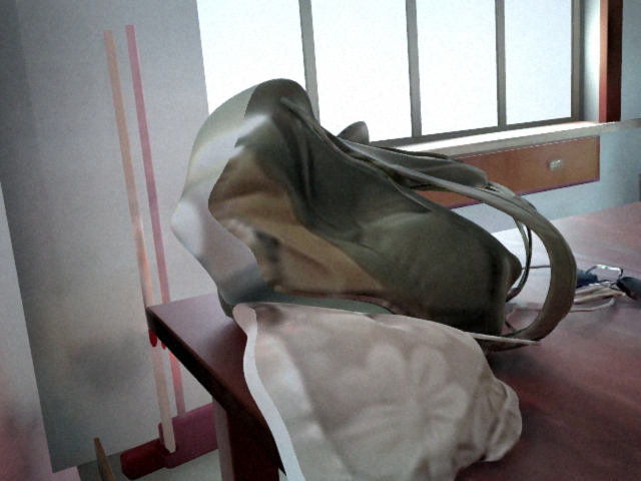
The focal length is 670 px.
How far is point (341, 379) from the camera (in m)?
0.396
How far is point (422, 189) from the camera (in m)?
0.636
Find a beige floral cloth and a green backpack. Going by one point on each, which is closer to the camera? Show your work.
Beige floral cloth: at (365, 399), depth ~ 39.0 cm
Green backpack: at (273, 212), depth ~ 51.6 cm
Depths: 39.0 < 51.6
Closer to the camera: beige floral cloth
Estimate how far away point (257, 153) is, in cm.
52.3
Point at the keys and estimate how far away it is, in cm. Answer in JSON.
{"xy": [601, 287], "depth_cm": 67.4}
